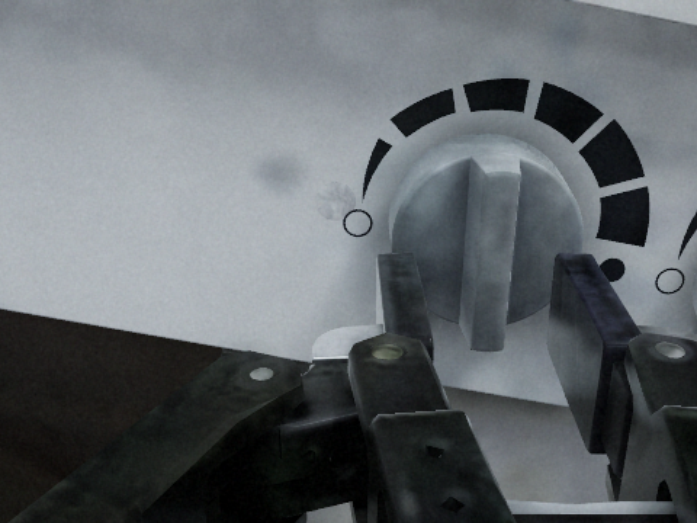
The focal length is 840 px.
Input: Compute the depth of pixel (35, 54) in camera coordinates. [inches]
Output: 6.7 inches
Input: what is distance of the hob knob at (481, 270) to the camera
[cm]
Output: 16.2 centimetres
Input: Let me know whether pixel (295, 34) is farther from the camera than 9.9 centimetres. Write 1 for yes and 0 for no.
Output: 1
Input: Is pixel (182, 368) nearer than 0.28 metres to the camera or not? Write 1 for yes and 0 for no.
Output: 0
